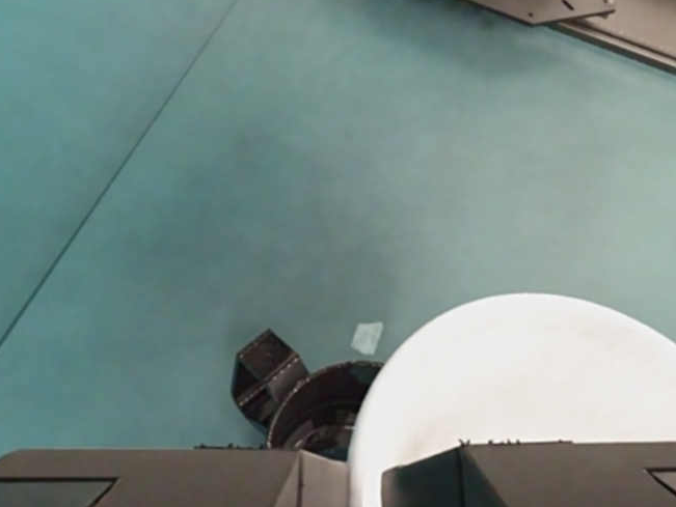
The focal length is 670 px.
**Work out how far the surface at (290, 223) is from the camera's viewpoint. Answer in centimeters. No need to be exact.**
Approx. 36 cm.

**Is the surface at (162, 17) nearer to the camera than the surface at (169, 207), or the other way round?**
The surface at (169, 207).

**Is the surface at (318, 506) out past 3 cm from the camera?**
Yes.

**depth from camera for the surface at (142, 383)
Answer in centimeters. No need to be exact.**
Approx. 29 cm.

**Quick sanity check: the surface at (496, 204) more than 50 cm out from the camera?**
No.

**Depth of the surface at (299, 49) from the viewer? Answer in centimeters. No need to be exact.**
Approx. 45 cm.

